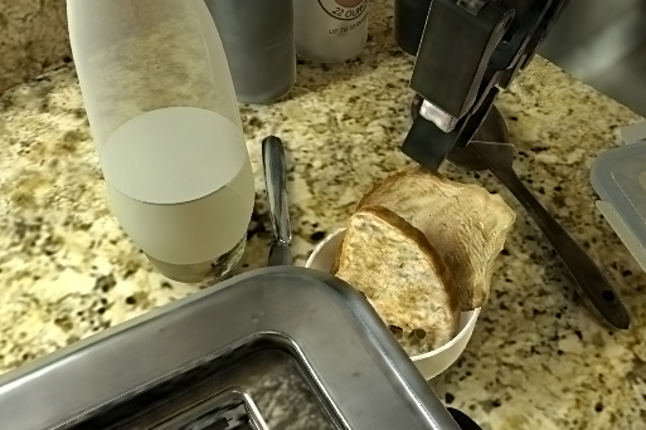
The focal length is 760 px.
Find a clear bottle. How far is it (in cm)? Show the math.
Location: (150, 67)
Edge pixels: (86, 111), (230, 75)
Span in pixels = √((230 − 86)² + (111 − 75)²) = 148 px
Real span ≈ 7.7 cm
Distance from the camera = focal length × real span ÷ span in pixels = 760 × 7.7 ÷ 148 = 39.5 cm
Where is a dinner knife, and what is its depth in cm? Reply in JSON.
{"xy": [277, 172], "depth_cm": 57.4}
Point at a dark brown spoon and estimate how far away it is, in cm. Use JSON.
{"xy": [496, 148], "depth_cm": 57.8}
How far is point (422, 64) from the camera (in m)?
0.319
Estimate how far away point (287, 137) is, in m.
0.611
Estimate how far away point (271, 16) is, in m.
0.572
